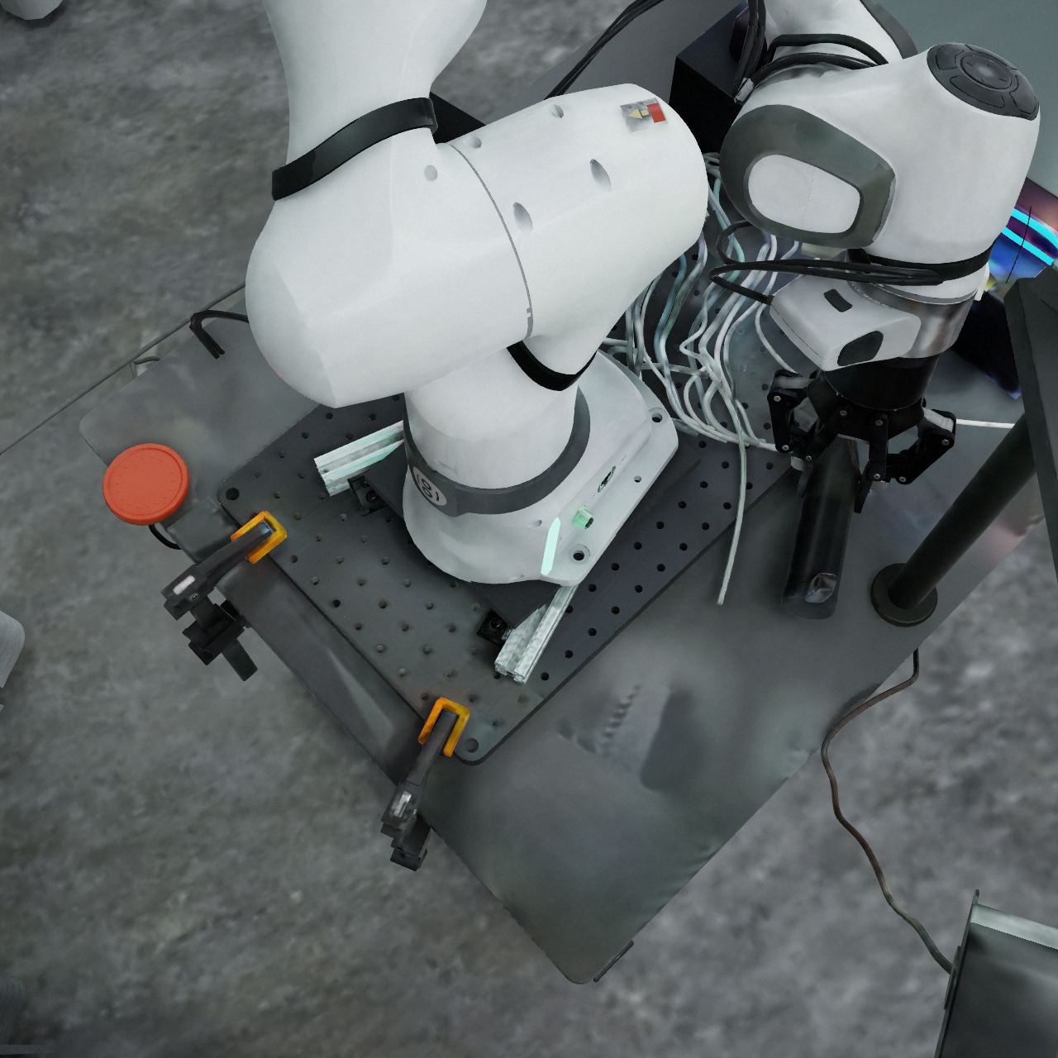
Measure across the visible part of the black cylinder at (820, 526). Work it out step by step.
Actual span ≈ 3.9 cm
Edge pixels: (798, 522), (849, 533)
Span in the image = √((849 - 798)² + (533 - 522)²) = 52 px
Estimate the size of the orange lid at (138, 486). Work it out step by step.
Actual span ≈ 6.9 cm
Edge pixels: (106, 503), (185, 463)
Span in the image = √((185 - 106)² + (503 - 463)²) = 89 px
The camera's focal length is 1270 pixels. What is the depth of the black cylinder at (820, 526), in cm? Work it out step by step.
Distance = focal length × actual span / span in the image = 1270 × 3.9 / 52 = 95.2 cm
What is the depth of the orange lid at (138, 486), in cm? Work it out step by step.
Distance = focal length × actual span / span in the image = 1270 × 6.9 / 89 = 98.5 cm
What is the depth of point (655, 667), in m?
0.98
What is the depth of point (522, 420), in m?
0.75
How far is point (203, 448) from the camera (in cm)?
104.7
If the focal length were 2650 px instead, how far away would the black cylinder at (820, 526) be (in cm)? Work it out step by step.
Distance = focal length × actual span / span in the image = 2650 × 3.9 / 52 = 198.8 cm
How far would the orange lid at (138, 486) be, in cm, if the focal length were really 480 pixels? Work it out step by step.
Distance = focal length × actual span / span in the image = 480 × 6.9 / 89 = 37.2 cm
